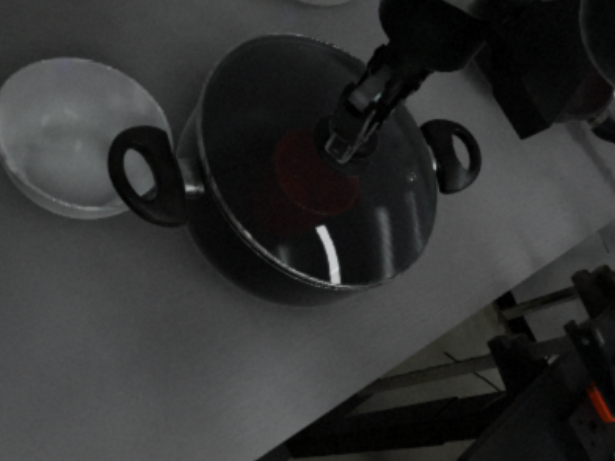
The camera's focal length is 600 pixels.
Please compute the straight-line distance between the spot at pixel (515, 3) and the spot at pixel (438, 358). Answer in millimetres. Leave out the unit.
1588

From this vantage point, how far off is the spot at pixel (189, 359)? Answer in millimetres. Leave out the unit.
538

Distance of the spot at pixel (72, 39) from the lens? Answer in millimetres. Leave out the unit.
596

